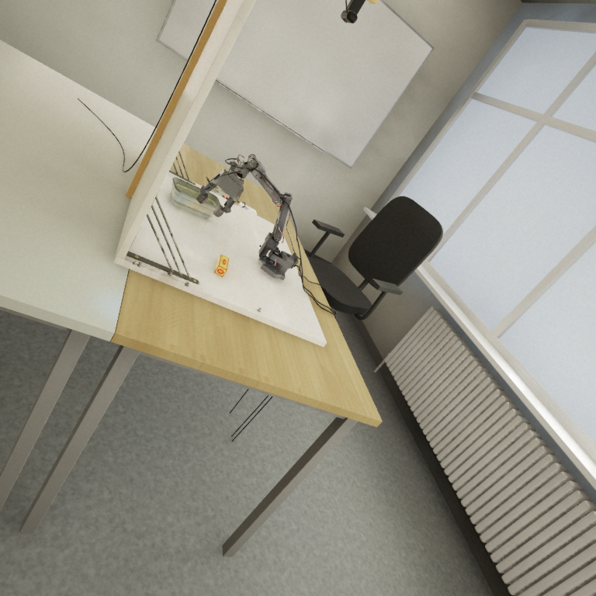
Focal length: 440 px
### Find the depth of pixel (201, 294).
~1.12 metres

### Find the depth of pixel (404, 275).
~2.67 metres

### Find the depth of pixel (573, 501).
~1.82 metres

### Find the depth of pixel (417, 466).
~2.53 metres

